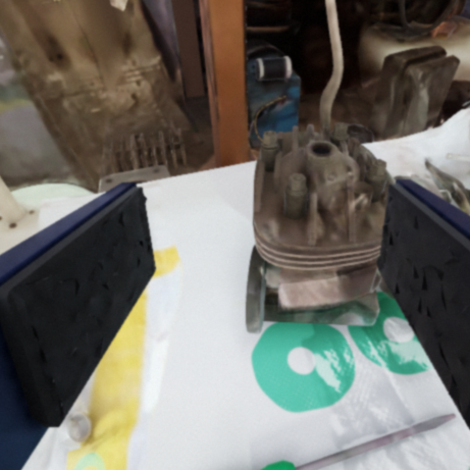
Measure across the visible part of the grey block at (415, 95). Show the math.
Actual size ≈ 12.5 cm
Opposite edges: (377, 86), (443, 102)
Size in the image = √((443 - 377)² + (102 - 86)²) = 68 px
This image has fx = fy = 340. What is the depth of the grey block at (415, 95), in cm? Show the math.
Distance from the camera = focal length · actual size / size in the image = 340 · 12.5 / 68 = 62.5 cm
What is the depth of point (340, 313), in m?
0.320
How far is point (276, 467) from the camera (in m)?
0.239
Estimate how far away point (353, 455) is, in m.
0.252
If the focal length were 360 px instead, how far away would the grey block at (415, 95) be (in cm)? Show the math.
Distance from the camera = focal length · actual size / size in the image = 360 · 12.5 / 68 = 66.2 cm
